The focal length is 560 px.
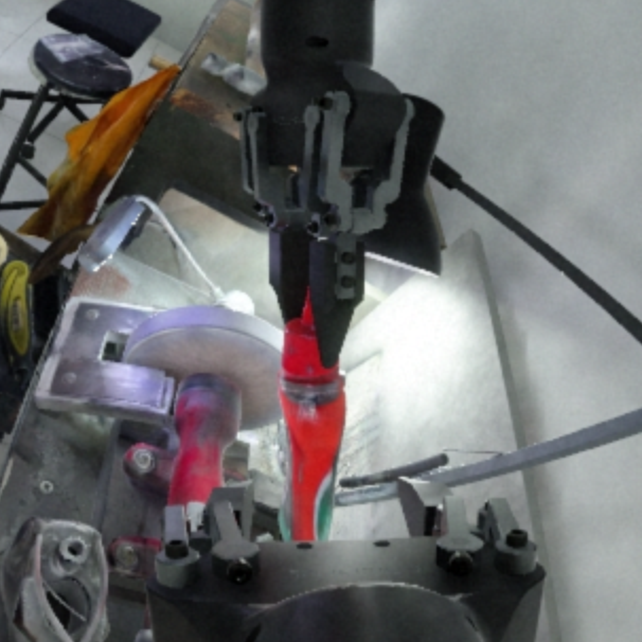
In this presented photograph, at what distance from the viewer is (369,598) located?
0.267 feet

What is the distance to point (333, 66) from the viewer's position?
7.97 inches

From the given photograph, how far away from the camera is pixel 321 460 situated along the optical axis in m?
0.254

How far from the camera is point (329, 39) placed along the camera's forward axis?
0.666ft

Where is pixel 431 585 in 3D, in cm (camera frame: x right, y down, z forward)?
(2.4, 5.7, 10.9)

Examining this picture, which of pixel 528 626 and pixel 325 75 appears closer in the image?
pixel 528 626

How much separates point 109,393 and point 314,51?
0.917 ft

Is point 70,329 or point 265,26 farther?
point 70,329

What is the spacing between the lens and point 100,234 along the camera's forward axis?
0.343 metres

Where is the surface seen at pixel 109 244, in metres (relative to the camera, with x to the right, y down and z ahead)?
(-0.137, -0.052, 0.344)

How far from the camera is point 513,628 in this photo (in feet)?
0.332

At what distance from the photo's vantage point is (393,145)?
0.214 metres

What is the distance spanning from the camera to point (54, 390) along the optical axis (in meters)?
0.372

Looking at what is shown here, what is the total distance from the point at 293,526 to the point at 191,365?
17.3 cm

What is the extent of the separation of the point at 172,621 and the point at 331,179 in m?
0.158

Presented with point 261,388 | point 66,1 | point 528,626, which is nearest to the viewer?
point 528,626

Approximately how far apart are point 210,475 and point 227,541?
253 mm
